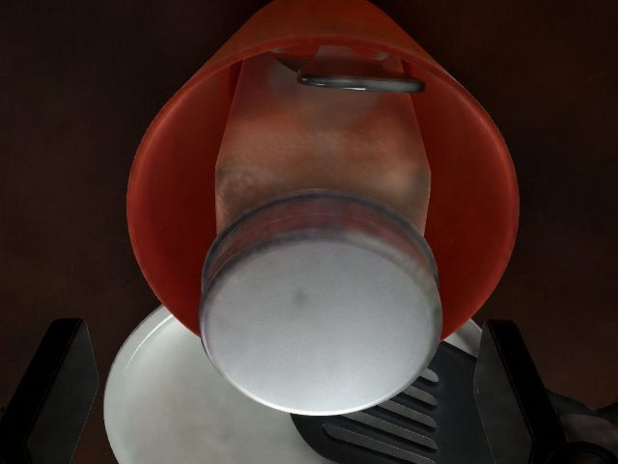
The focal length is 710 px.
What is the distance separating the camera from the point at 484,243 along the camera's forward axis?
6.03 inches

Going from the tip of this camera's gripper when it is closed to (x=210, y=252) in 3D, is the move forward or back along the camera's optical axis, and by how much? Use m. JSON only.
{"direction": "back", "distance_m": 0.041}

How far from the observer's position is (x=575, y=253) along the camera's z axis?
0.803ft

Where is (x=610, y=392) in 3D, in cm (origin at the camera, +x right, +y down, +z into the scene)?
(11.8, 6.3, 27.9)

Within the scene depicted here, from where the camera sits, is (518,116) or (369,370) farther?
(518,116)

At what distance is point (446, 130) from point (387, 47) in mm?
60

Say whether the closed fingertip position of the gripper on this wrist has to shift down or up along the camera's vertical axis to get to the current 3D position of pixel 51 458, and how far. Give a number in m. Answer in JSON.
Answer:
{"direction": "down", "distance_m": 0.023}

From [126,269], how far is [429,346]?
0.493 feet

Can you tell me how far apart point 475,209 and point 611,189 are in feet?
0.313

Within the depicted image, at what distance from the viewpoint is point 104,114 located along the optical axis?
0.220 meters

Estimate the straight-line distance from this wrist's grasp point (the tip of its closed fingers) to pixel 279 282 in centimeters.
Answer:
5.3

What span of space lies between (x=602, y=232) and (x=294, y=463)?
5.82 inches

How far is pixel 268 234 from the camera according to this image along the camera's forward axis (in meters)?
0.116

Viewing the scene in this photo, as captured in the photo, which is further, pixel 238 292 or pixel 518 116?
pixel 518 116

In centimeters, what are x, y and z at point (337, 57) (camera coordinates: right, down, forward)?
(0.4, -2.6, 10.5)

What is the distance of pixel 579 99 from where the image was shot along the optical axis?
21.6cm

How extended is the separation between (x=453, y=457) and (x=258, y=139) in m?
0.146

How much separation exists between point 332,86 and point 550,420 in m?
0.082

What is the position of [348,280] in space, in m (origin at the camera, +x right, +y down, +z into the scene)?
(0.006, 0.008, 0.118)

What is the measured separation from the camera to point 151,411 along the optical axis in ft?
0.830

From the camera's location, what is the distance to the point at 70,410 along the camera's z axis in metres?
0.144

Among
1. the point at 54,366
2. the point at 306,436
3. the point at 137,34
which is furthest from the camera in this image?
the point at 306,436

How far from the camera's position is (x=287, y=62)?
0.163 m

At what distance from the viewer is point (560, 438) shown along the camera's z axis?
4.80 inches

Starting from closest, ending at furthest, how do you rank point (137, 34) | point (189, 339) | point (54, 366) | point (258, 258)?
point (258, 258) < point (54, 366) < point (137, 34) < point (189, 339)

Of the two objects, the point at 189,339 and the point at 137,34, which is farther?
the point at 189,339

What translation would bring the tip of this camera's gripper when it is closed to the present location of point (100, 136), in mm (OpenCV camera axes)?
(-60, -49, 53)
